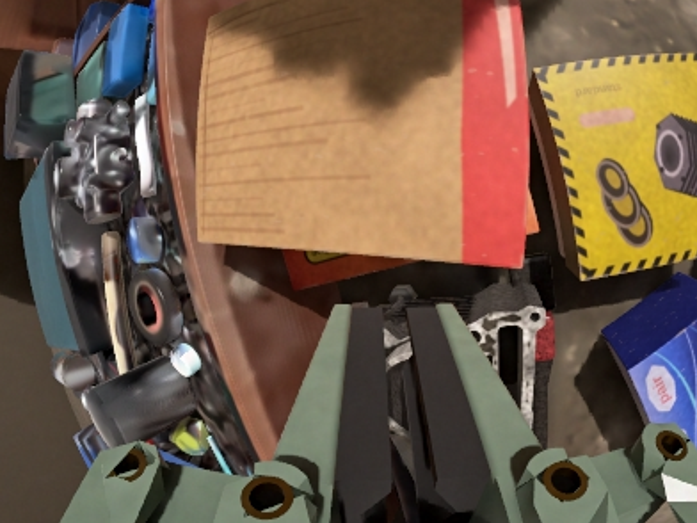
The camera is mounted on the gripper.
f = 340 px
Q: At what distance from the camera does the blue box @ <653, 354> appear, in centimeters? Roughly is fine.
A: ~14 cm
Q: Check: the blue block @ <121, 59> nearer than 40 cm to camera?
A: Yes
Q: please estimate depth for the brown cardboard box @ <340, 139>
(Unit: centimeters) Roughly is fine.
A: ~12 cm
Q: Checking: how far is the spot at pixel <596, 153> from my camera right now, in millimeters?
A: ~141 mm
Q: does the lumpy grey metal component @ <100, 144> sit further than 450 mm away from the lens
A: No
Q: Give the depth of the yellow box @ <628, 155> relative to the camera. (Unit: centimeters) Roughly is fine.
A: ~13 cm
